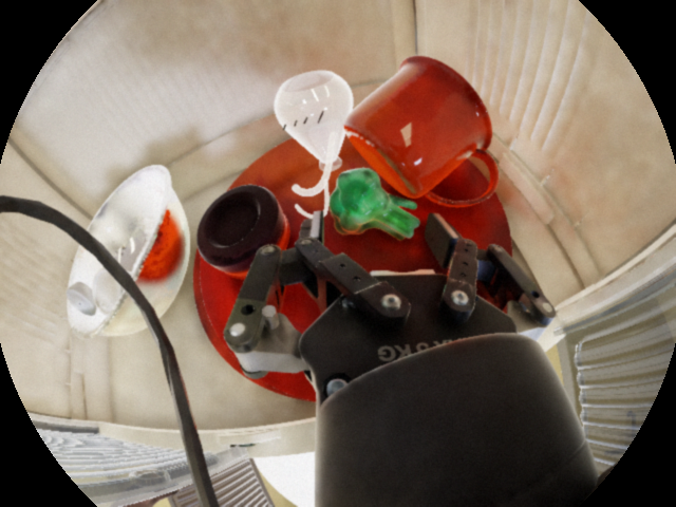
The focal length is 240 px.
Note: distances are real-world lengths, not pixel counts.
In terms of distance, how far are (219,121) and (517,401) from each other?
28.4 cm

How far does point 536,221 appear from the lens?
0.130m

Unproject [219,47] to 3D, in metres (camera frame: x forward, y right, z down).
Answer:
(0.138, -0.104, -0.181)

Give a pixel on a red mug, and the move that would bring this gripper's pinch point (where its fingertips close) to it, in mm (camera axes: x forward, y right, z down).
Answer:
(401,129), offset (-52, 9, -44)

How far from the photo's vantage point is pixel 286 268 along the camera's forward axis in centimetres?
11.3

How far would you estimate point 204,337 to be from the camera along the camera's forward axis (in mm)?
171

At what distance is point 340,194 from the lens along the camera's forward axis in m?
0.145

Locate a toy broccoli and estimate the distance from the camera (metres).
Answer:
(373, 204), 0.142 metres

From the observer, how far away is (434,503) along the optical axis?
1.9cm

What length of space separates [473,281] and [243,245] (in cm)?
12.5

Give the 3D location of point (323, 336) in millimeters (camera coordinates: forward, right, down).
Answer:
(73, -4, 26)

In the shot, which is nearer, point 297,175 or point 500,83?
point 500,83

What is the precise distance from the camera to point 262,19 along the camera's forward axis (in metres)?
0.129

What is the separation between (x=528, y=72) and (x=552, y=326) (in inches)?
6.14

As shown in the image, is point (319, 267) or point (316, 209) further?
point (316, 209)

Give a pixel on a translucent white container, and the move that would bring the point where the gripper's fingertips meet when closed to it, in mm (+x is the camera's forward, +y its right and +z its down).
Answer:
(307, 102), offset (-30, -46, -78)

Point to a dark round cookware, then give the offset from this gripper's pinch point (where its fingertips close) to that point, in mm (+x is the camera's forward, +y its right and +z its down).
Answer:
(261,214), offset (-23, -75, -1)

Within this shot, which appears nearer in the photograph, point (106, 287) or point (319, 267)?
point (319, 267)

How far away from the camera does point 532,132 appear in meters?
0.108

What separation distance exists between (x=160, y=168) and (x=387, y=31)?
259 mm

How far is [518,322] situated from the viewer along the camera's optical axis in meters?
0.080
